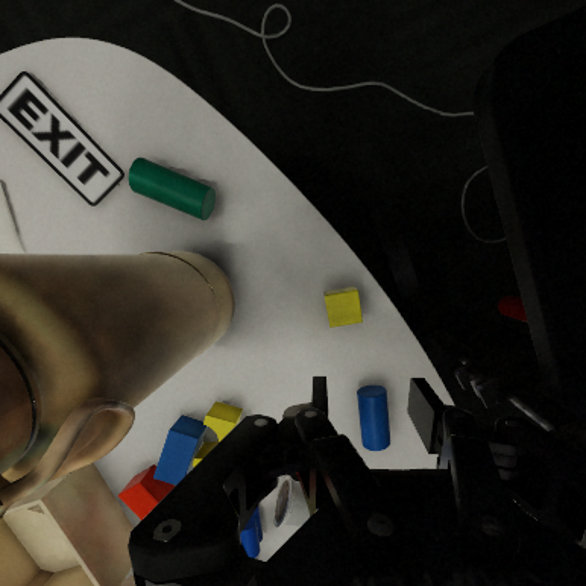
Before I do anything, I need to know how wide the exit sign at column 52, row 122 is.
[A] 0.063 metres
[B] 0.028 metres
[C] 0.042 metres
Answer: C
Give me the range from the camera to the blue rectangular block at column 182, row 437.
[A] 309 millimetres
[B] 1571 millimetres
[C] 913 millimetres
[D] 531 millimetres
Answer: A
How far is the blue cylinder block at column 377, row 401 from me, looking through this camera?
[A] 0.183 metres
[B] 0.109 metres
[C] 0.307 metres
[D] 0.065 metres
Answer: C
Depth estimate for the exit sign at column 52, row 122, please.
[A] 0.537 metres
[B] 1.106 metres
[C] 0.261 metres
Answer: C
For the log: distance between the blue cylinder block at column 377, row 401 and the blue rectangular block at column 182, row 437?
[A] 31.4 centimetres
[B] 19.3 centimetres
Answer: B
